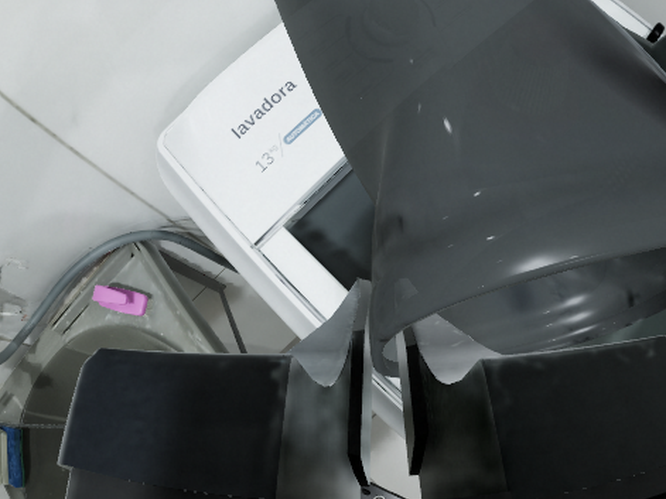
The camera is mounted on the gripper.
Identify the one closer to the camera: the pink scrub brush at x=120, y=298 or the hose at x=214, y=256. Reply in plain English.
In this photo, of the pink scrub brush at x=120, y=298 and the hose at x=214, y=256, the one closer to the camera is the pink scrub brush.

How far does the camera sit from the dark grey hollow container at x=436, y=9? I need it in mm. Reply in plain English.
The distance between the camera and the dark grey hollow container at x=436, y=9 comes out to 94 millimetres.

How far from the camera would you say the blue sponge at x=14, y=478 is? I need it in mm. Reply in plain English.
The camera sees the blue sponge at x=14, y=478 at a depth of 493 millimetres.

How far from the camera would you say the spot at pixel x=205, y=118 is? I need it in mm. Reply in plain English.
The range from the camera to the spot at pixel x=205, y=118 is 408 millimetres.

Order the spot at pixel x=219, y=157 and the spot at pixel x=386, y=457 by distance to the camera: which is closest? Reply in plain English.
When the spot at pixel x=219, y=157 and the spot at pixel x=386, y=457 are compared by distance to the camera, the closer is the spot at pixel x=219, y=157.

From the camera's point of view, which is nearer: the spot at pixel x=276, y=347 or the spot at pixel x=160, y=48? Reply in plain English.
Between the spot at pixel x=276, y=347 and the spot at pixel x=160, y=48, the one more in the foreground is the spot at pixel x=160, y=48.

